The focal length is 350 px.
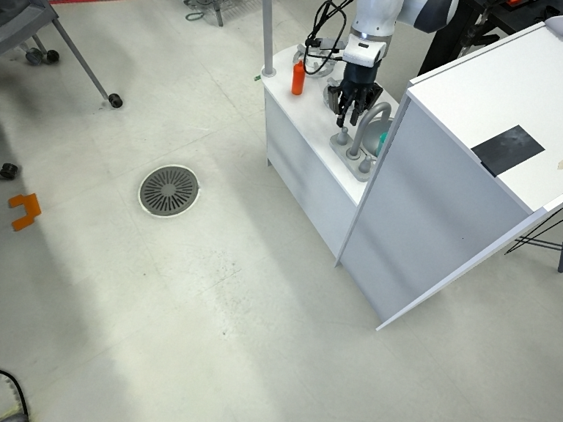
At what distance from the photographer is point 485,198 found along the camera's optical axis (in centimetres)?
51.3

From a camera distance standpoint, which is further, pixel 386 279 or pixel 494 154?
pixel 386 279

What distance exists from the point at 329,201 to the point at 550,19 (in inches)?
24.25

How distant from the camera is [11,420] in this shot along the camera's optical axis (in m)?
1.004

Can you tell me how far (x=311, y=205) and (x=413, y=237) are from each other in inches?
19.29

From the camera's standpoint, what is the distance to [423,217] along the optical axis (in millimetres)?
668

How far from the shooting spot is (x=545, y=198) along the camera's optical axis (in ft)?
1.420

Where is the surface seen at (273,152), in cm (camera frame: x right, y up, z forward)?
(-2.8, 21.5, 130.0)

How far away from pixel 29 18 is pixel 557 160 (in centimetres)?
151.9

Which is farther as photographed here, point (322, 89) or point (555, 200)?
point (322, 89)

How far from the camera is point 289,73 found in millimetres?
1075

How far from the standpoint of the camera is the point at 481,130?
1.587 feet

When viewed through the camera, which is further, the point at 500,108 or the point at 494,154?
the point at 500,108

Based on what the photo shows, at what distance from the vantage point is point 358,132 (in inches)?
32.69

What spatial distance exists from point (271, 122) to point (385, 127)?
37.4 cm

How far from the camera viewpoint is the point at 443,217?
2.026 feet

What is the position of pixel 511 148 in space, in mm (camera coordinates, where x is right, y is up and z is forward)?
(306, 84, 469)
